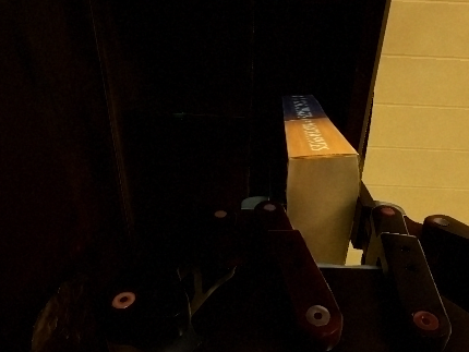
Query: Would you say the end effector should go up or down, in its camera view, to point directly at pixel (64,215)?
Result: down
Query: How far do I need to slide sideways to line up with pixel (48,147) in cm? Leave out the unit. Positive means left.
Result: +18
Query: What's the remaining forward stroke to pixel (157,162) in cm? Leave out the unit.
Result: 28
Query: Operator check: pixel (157,162) left or right of TCP?
Result: left
Query: Pixel (64,215), left or right of the fingertips, and how much in cm? Leave out the unit. Count left as positive.
Result: +18
